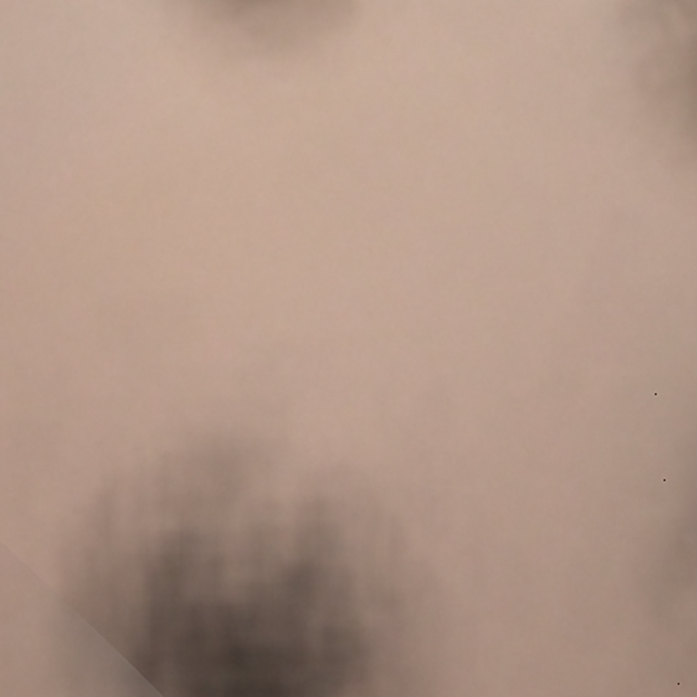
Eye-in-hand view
The point at (222, 315) is at a depth of 0.283 m.
From where the picture was taken, the point at (604, 74) is about 0.299 m away.
The z-distance from the camera to the point at (153, 415) is 0.279 m.
Seen from the camera, the point at (673, 385) lies at a depth of 0.291 m.
